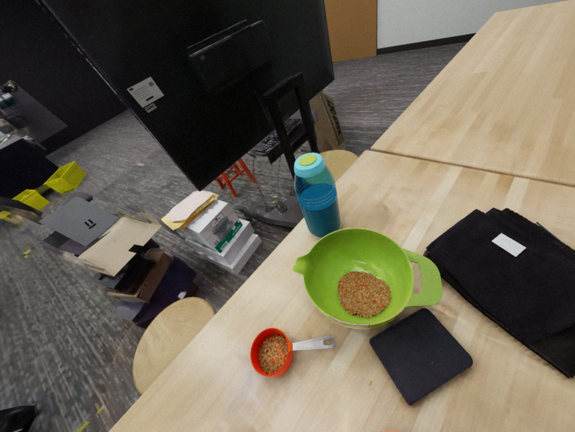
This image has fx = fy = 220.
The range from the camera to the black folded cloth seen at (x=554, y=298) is 31.8 cm.
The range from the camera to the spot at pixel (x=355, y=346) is 38.0 cm.
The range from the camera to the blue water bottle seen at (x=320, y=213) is 47.6 cm.
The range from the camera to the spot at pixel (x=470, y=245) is 40.1 cm.
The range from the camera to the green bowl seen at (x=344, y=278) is 45.6 cm.
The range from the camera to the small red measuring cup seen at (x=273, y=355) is 40.4 cm.
